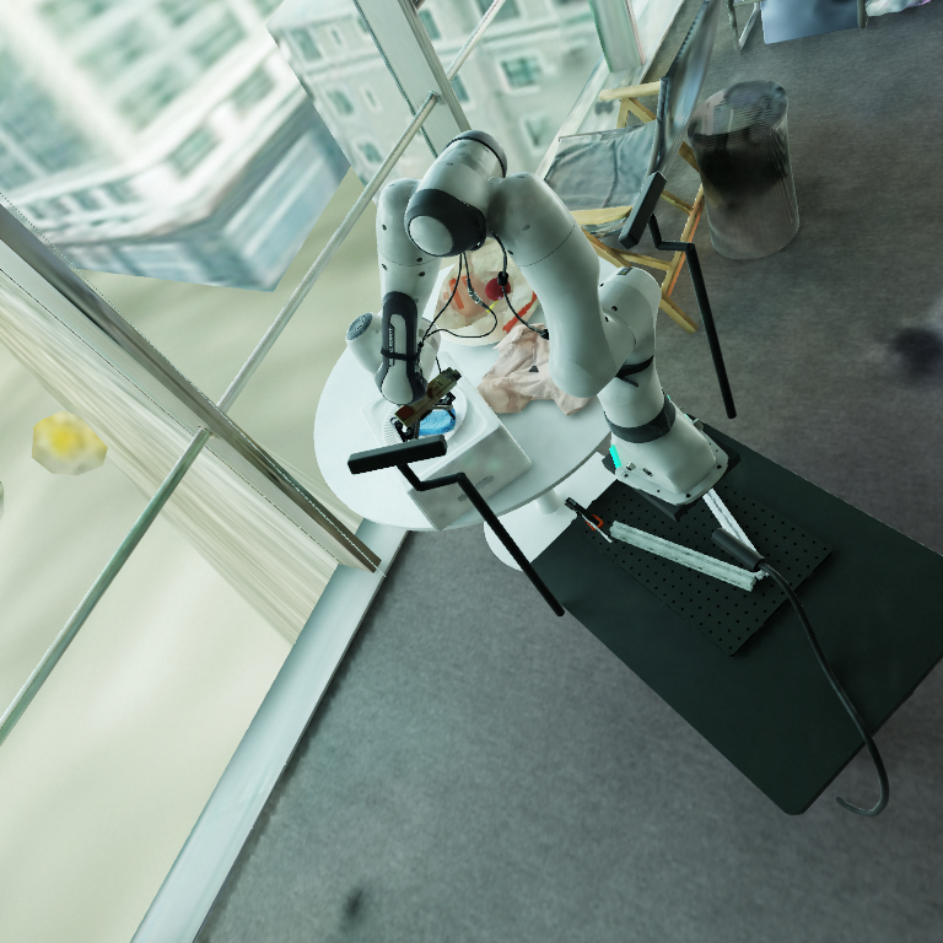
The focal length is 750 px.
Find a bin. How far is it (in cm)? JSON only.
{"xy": [744, 111], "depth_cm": 258.9}
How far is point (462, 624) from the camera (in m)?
2.543
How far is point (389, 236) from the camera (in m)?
1.193
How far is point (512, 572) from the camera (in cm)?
257.6
